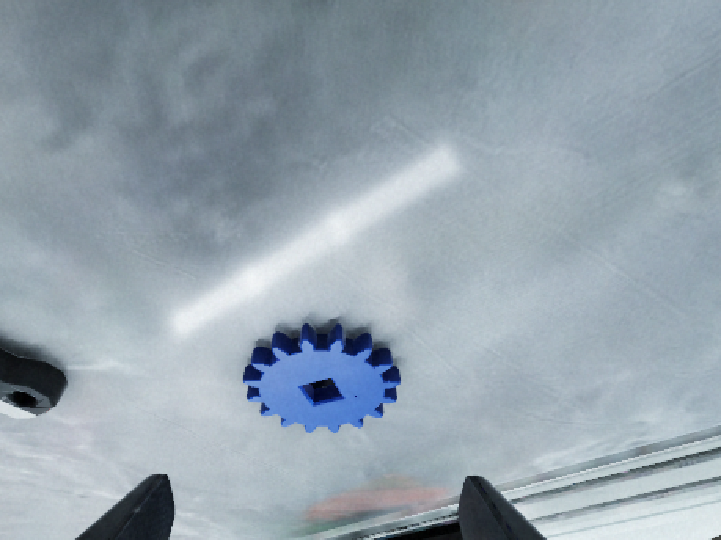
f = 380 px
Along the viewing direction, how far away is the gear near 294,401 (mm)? Around 127 mm.
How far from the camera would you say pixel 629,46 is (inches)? The depth is 3.1 in.
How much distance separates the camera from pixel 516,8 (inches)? Approximately 2.9 in.
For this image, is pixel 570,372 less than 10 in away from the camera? yes
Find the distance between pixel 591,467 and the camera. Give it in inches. Looks like 6.8 in.
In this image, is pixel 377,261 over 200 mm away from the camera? no
